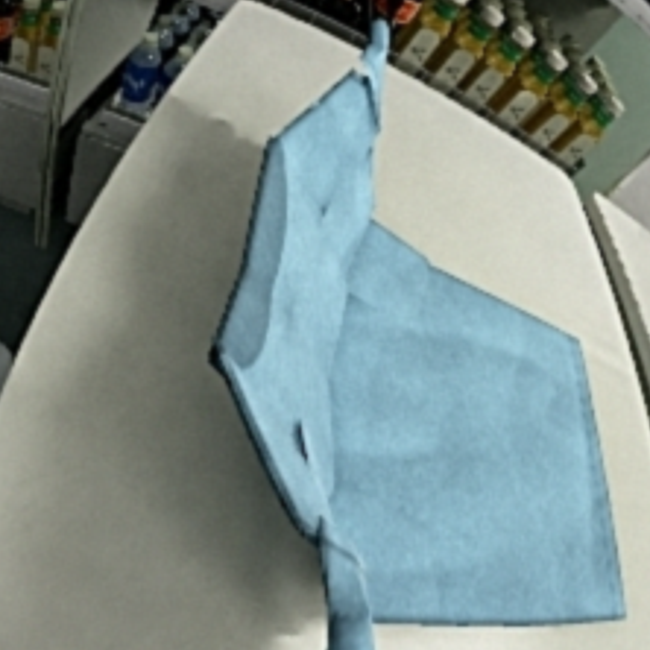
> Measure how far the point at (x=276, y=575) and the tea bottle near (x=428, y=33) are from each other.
82.4 cm
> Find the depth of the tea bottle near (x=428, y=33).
77.5 cm
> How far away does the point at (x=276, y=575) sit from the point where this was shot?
26.2 cm
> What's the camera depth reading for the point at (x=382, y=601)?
25.9 cm
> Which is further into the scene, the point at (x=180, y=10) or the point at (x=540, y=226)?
the point at (x=180, y=10)
